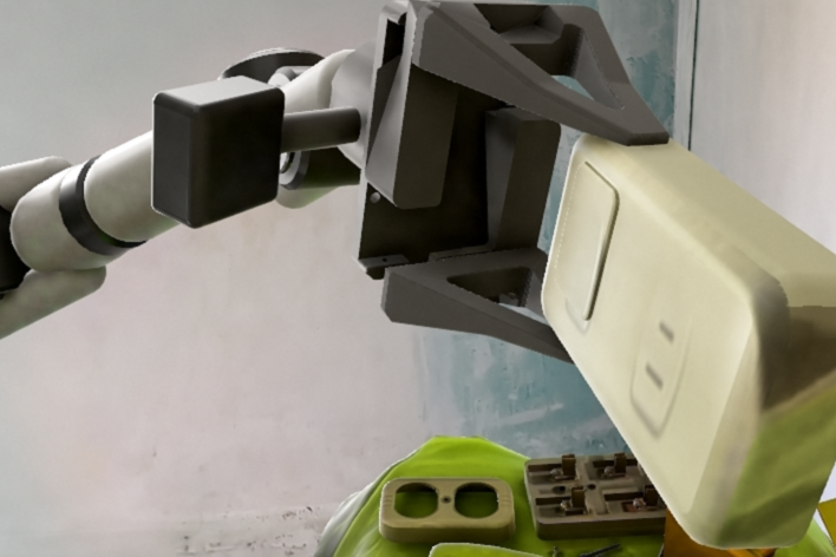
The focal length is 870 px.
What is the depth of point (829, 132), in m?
0.78
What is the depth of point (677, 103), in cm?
151.6
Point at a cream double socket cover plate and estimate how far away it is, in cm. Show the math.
Pixel: (503, 526)
Edges: (380, 510), (513, 510)
Size in the image = 513 - 380 = 133 px
True size ~ 8.4 cm
Distance = focal length * true size / size in the image = 870 * 8.4 / 133 = 54.9 cm
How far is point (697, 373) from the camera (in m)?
0.18
